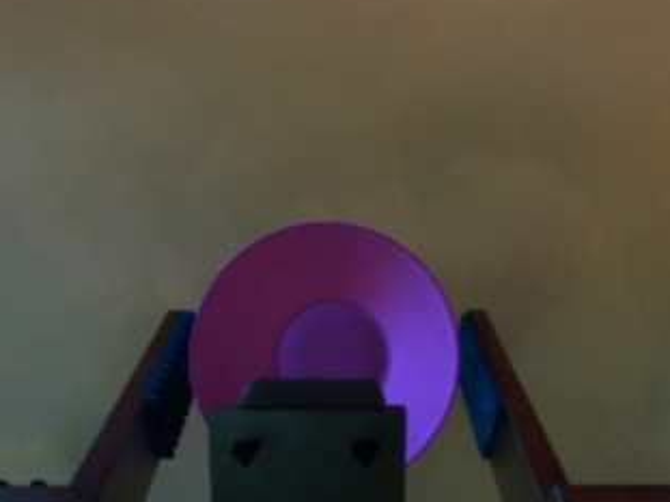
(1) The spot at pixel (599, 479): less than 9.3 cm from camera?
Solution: No.
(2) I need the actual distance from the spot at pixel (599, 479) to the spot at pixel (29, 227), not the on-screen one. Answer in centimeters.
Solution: 28.4 cm.
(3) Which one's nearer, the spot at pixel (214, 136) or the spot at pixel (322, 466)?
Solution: The spot at pixel (322, 466).
